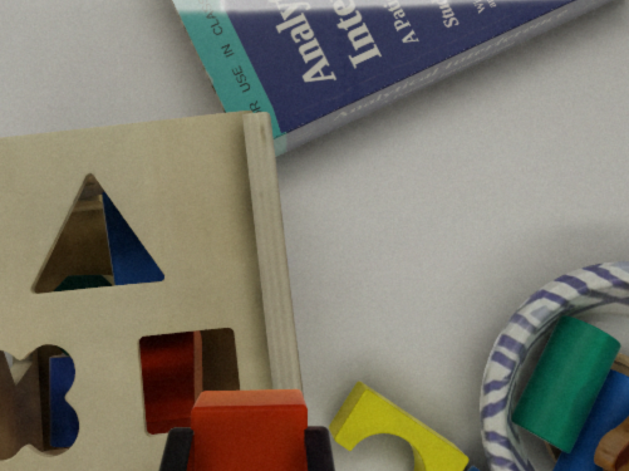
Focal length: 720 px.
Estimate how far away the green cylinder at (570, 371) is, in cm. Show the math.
Real size: about 6.0 cm
Edge pixels: (538, 438), (593, 326)
Size in pixels = sqrt((593 - 538)^2 + (438 - 326)^2) = 125 px
Depth = focal length * real size / size in pixels = 720 * 6.0 / 125 = 34.6 cm
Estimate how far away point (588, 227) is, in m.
0.395
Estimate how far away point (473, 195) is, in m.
0.398
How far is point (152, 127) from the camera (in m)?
0.271
